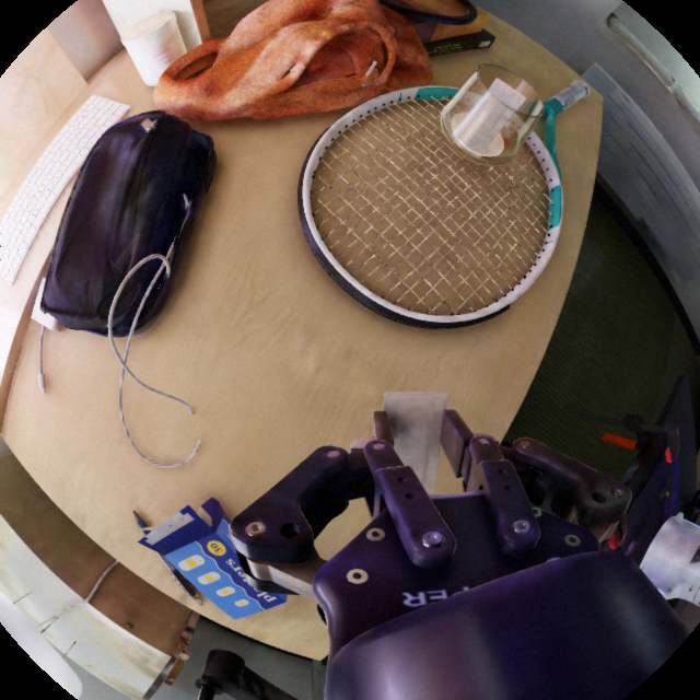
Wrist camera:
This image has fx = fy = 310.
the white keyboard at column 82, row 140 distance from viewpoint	0.218 meters
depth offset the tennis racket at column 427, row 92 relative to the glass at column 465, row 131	0.044 meters
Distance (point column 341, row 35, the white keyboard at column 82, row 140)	0.343 meters
